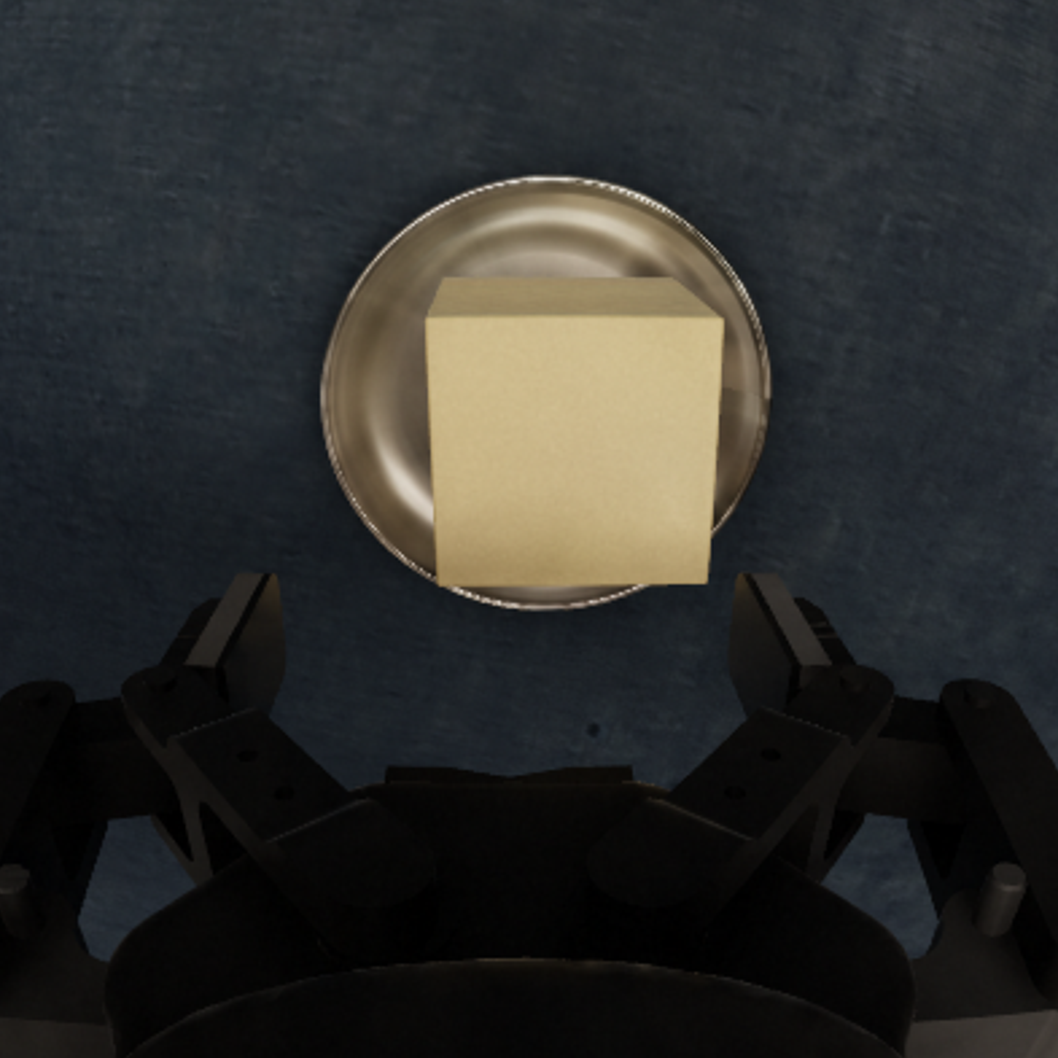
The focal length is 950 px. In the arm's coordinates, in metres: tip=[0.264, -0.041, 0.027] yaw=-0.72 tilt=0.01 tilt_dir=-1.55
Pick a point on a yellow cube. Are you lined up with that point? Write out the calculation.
Yellow cube: at (628, 450)
Going straight down, the gripper lands at: (504, 503)
Offset right in the picture ≈ 0.030 m
Offset up in the picture ≈ 0.013 m
Picture right, in the arm's axes = (cos(yaw), sin(yaw)) = (cos(-0.72), sin(-0.72)) = (0.752, -0.659)
Picture up, in the arm's axes = (-sin(yaw), cos(yaw)) = (0.659, 0.752)
Move = offset right · picture right + offset up · picture up = 0.030 · (0.752, -0.659) + 0.013 · (0.659, 0.752) = (0.031, -0.010) m
New position = tip + move = (0.264, -0.041) + (0.031, -0.010) = (0.295, -0.051) m
Length of the move = √(0.031² + (-0.010)²) = 0.033 m
Lined up (within 0.02 m)? 0.033 ≥ 0.02, so no
